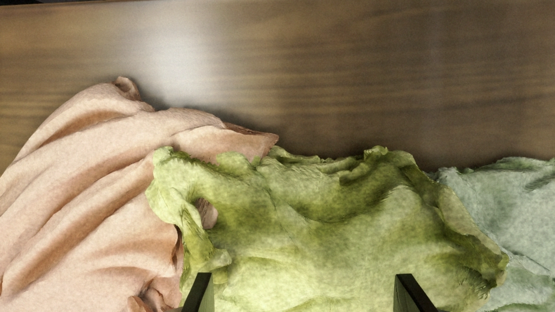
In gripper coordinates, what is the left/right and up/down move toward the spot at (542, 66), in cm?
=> 14.7 cm to the right, 10.8 cm up
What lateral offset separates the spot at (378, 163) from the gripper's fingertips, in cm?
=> 4.8 cm to the right
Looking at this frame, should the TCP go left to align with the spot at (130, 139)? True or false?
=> True
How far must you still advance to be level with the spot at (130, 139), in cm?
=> Around 3.1 cm
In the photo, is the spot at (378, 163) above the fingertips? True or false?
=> True
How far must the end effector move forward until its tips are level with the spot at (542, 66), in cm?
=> Around 5.6 cm
